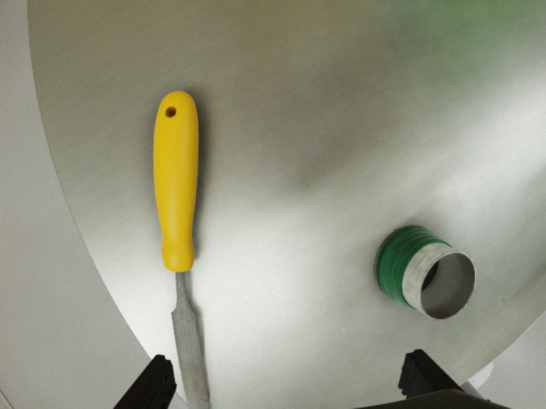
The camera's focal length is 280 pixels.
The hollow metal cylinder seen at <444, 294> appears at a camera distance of 6 in.
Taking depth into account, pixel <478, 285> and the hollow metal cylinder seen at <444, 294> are 3 in apart.
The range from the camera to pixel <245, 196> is 7 in.
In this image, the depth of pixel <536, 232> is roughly 7 in.
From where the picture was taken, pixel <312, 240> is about 7 in away.
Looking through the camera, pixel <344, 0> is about 7 in away.
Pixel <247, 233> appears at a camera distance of 7 in.
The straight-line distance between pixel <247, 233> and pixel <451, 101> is 7 in.
